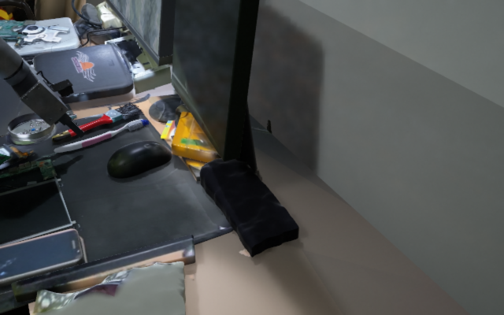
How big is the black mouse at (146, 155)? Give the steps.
Real size ≈ 11.9 cm
Endpoints: (107, 168), (168, 148)
Size in pixels = √((168 - 107)² + (168 - 148)²) = 64 px
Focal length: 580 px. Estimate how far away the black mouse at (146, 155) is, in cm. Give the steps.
Depth = focal length × real size / size in pixels = 580 × 11.9 / 64 = 107.8 cm
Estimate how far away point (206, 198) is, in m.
1.002
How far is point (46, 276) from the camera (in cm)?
82.8
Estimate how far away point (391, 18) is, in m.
0.757
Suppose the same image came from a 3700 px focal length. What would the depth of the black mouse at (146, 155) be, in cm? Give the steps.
Depth = focal length × real size / size in pixels = 3700 × 11.9 / 64 = 688.0 cm
